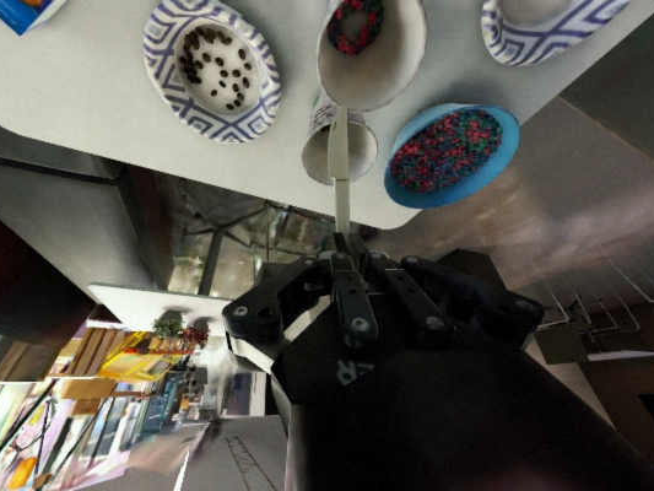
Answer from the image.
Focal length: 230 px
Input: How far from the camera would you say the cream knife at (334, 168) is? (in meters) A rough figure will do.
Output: Roughly 0.18 meters.
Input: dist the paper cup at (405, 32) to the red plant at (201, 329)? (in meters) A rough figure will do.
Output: Just about 1.35 meters.
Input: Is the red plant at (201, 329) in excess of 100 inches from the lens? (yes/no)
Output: No.
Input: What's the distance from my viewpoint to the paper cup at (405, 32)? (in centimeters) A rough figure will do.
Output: About 21 centimeters.
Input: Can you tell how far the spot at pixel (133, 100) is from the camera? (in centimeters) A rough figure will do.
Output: I'd say 29 centimeters.
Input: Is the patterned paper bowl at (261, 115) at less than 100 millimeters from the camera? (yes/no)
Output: No.
